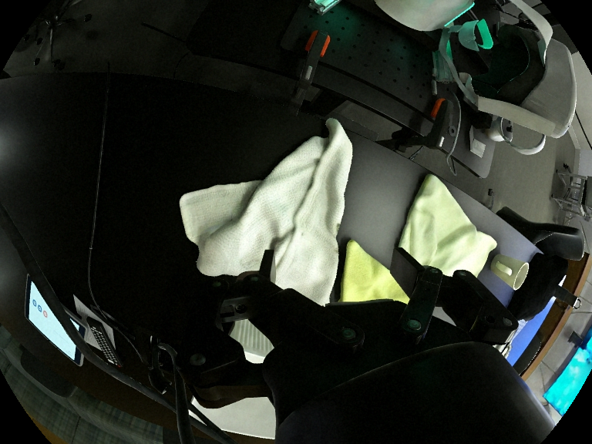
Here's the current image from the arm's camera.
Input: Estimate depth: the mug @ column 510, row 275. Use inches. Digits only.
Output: 16.1
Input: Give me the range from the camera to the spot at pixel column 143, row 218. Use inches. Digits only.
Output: 14.1
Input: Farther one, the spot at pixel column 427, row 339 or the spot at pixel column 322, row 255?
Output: spot at pixel column 322, row 255
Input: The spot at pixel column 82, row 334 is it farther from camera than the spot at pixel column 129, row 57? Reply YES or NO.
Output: NO
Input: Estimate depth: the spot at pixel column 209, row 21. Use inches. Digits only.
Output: 9.4
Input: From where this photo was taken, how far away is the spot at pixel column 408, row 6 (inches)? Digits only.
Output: 7.0
